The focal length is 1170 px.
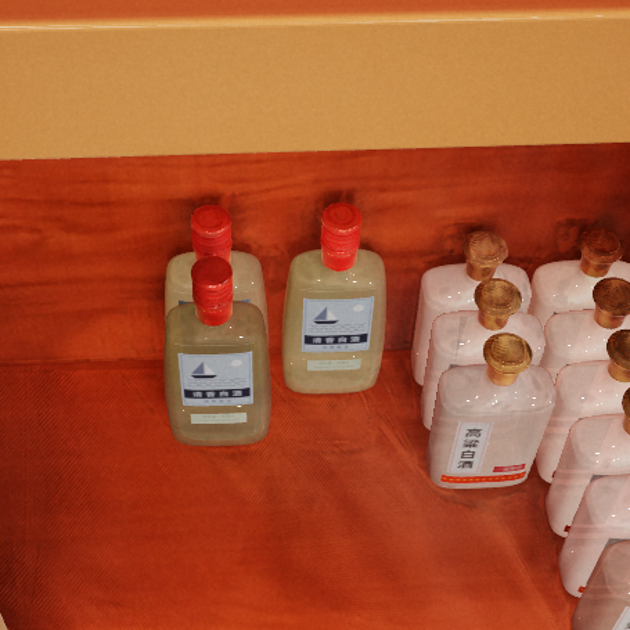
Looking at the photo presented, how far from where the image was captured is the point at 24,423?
2.472ft

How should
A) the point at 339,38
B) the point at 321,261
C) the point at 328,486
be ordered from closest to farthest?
the point at 339,38
the point at 321,261
the point at 328,486

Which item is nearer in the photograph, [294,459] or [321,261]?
[321,261]

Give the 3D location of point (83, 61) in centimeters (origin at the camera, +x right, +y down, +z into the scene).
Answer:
(-4.9, -5.4, 25.0)

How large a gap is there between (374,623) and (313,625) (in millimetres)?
35

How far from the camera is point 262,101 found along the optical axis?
26.3 centimetres

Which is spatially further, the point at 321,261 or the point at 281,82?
the point at 321,261

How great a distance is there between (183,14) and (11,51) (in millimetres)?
37

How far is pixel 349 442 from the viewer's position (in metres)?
0.753

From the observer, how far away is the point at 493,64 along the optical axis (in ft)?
0.849

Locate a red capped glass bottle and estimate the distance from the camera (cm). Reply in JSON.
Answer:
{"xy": [200, 373], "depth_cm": 67.8}

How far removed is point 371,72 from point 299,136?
0.96 inches

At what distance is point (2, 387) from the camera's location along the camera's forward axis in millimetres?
770

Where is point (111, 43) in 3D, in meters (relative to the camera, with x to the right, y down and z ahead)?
(-0.043, -0.057, 0.246)

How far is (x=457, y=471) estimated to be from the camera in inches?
28.05

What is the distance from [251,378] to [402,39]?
44.9cm

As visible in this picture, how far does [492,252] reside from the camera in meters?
0.685

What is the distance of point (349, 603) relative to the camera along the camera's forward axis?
0.686 m
